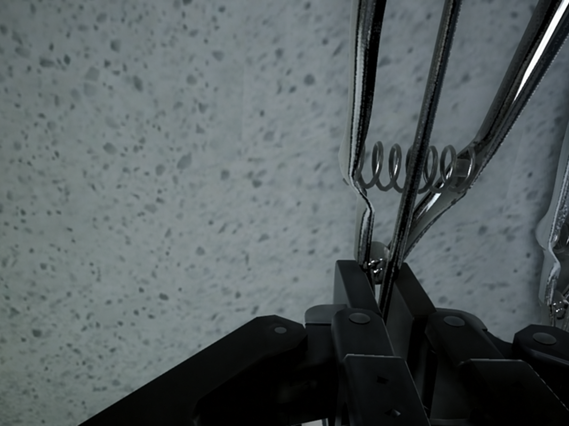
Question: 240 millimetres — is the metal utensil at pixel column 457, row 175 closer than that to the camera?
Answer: yep

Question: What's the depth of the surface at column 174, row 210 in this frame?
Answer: ~223 millimetres

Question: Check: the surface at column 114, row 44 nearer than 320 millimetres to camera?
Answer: yep

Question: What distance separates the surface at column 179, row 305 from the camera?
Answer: ~243 millimetres

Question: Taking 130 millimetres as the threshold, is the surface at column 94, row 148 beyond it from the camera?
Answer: yep

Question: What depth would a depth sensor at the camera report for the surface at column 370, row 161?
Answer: ~216 millimetres

